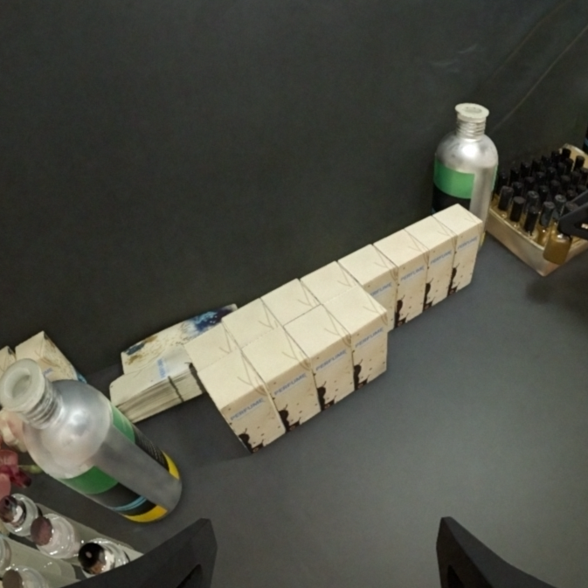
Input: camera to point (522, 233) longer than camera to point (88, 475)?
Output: Yes.
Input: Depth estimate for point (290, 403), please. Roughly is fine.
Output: 32 centimeters.
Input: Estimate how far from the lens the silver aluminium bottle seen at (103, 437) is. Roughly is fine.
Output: 23 centimeters.
